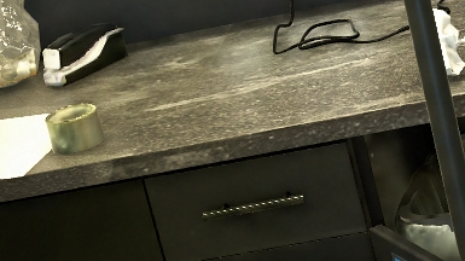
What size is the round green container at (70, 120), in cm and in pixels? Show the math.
Real span: about 7.7 cm
Edge pixels: (49, 135), (100, 121)
Apparent span = sqrt((100 - 49)^2 + (135 - 121)^2) = 53 px
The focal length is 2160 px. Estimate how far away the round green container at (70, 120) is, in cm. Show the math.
Distance from the camera = focal length * real span / apparent span = 2160 * 7.7 / 53 = 313.8 cm
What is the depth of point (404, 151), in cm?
348.0
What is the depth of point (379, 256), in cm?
312.9
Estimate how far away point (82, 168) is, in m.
3.136
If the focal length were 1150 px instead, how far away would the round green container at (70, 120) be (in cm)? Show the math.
Distance from the camera = focal length * real span / apparent span = 1150 * 7.7 / 53 = 167.1 cm
